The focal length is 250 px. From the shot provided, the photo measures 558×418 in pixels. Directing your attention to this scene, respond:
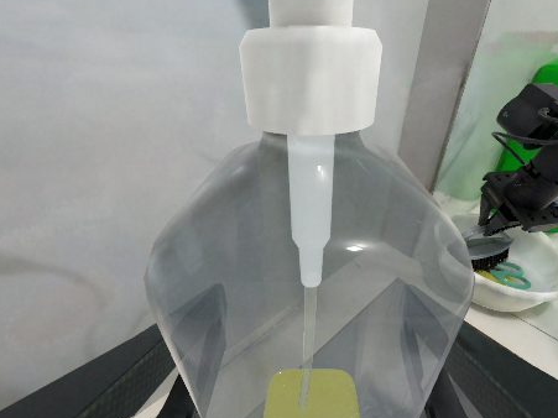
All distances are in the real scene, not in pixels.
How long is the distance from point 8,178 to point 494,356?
9.64 inches

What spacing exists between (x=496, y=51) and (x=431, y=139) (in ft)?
0.506

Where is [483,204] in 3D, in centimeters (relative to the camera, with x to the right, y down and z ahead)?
(33.7, -0.9, 37.1)

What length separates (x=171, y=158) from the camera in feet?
0.727

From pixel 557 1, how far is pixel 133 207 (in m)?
0.744

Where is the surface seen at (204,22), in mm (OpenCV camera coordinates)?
(-52, -139, 190)

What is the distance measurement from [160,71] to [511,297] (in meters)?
0.503

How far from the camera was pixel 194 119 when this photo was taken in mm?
217

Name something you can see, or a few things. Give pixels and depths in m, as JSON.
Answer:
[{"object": "green handled scissors", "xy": [499, 271], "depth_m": 0.412}, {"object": "grey scrub brush", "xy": [475, 250], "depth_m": 0.410}]

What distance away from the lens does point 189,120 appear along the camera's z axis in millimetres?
216

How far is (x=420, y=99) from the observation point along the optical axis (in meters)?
0.367

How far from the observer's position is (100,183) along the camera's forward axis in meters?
0.203

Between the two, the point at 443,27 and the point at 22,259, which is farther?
the point at 443,27

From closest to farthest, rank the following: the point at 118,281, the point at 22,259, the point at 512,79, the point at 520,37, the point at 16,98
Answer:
the point at 16,98
the point at 22,259
the point at 118,281
the point at 520,37
the point at 512,79

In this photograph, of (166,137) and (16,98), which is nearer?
(16,98)

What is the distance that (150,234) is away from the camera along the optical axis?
24.1 centimetres

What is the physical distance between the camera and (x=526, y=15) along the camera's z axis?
0.331 meters

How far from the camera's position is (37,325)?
8.85 inches
